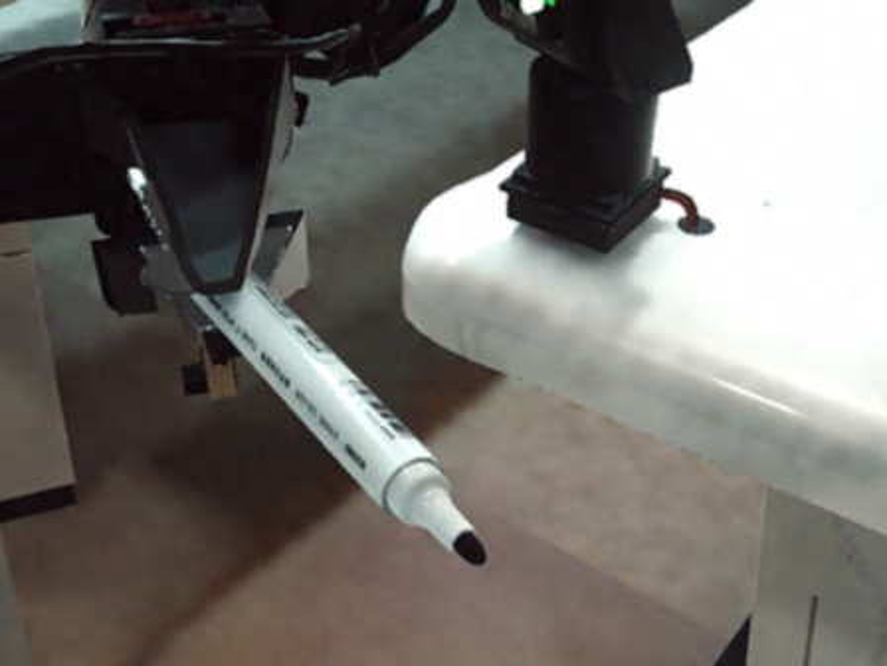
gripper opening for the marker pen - 15 mm
